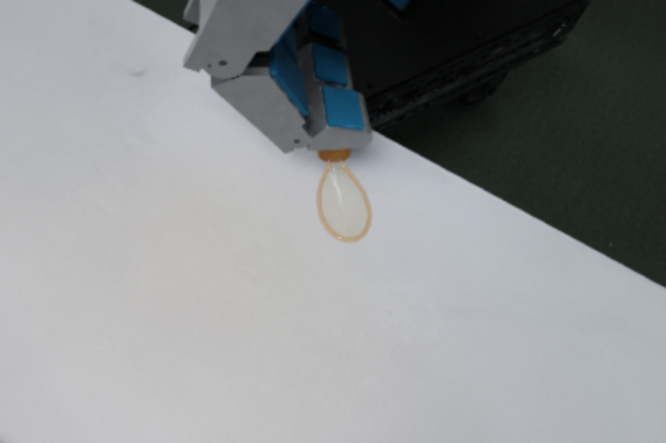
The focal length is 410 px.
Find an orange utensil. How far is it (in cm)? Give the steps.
Position in the image: (338, 213)
Opposite edges: (316, 203), (363, 187)
Span in the image = sqrt((363 - 316)^2 + (203 - 187)^2) = 50 px
Physical span: about 2.7 cm
Depth = focal length * physical span / span in the image = 410 * 2.7 / 50 = 22.1 cm
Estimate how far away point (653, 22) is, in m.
1.282
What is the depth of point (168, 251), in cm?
20.4
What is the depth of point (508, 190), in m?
0.992
